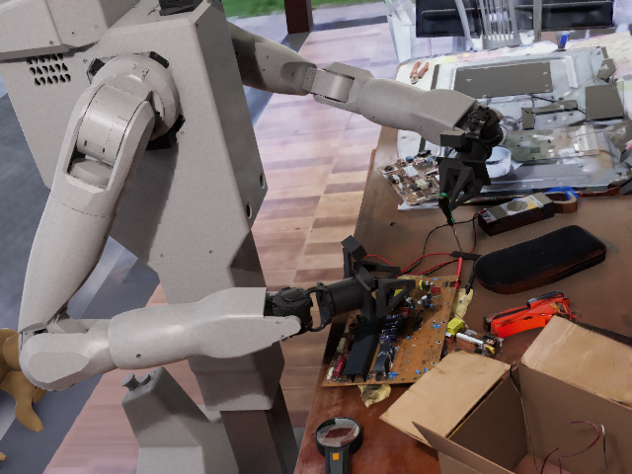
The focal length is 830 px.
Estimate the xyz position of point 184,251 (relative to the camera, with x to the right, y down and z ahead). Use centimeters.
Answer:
(-25.9, 2.8, 162.6)

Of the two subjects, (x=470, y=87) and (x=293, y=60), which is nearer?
(x=293, y=60)

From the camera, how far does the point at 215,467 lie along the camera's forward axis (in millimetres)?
2008

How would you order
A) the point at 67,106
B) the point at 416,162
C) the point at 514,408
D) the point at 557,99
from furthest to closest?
the point at 557,99 > the point at 416,162 > the point at 67,106 > the point at 514,408

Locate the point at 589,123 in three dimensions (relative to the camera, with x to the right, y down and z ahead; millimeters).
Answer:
(745, -308, 2255)

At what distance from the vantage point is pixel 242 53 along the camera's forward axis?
1.75 meters

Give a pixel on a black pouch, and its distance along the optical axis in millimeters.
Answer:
[503,264], 1746 millimeters

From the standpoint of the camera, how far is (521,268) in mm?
1721

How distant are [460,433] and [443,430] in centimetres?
2.9

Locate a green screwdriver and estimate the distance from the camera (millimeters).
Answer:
(450,222), 1623 millimeters

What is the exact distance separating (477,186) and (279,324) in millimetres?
515

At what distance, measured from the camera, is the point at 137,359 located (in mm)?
1408

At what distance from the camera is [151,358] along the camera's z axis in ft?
4.62

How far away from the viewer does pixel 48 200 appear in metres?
1.37

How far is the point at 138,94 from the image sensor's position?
1355mm

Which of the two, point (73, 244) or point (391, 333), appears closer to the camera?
point (73, 244)

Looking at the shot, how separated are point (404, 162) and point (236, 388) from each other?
0.79 m

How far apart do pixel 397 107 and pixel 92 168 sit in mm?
721

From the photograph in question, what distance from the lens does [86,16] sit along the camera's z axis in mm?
1386
